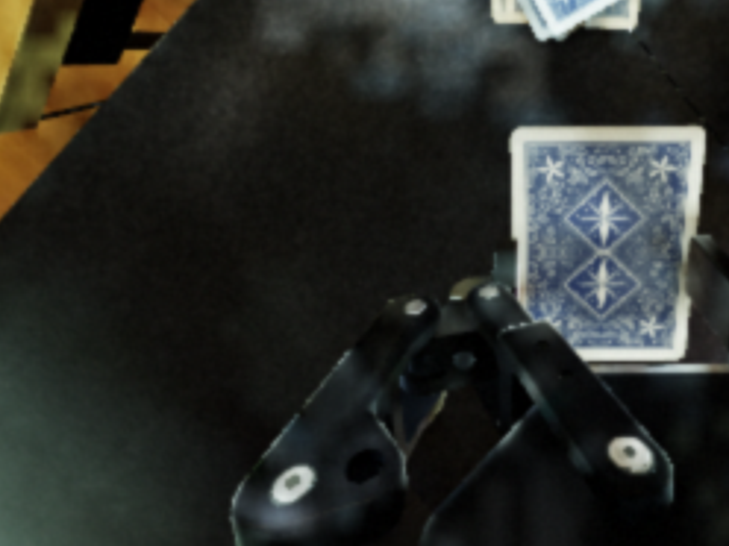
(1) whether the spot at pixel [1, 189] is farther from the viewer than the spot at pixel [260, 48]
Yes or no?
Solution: Yes.
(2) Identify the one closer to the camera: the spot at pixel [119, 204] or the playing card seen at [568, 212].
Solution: The playing card seen at [568, 212].
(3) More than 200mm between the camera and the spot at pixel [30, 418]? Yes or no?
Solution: Yes.
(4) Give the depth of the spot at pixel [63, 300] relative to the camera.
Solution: 348mm.
